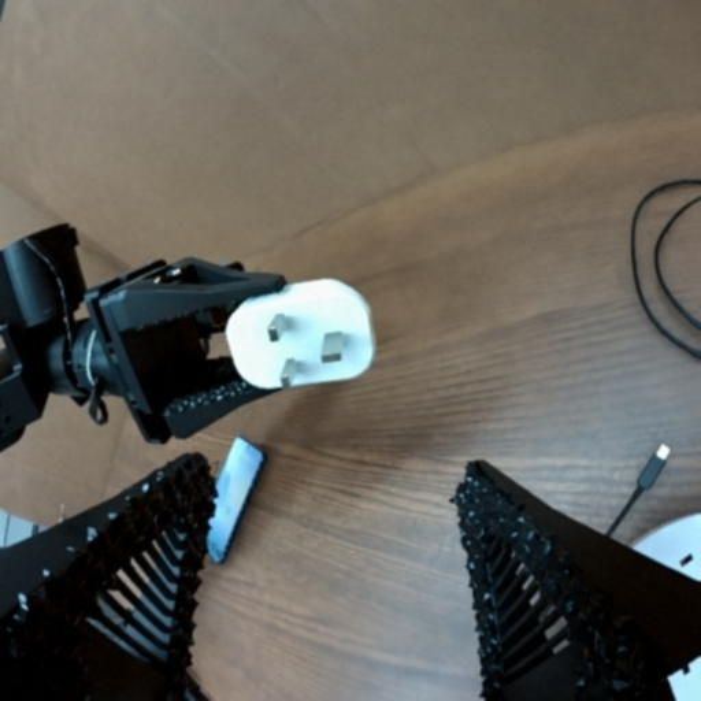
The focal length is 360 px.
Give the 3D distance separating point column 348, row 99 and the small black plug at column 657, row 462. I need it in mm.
474 mm
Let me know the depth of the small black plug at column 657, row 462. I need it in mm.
155 mm
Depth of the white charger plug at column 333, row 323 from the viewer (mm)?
157 mm
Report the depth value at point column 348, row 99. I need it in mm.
364 mm
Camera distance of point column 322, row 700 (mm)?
206 mm
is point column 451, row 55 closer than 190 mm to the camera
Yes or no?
No
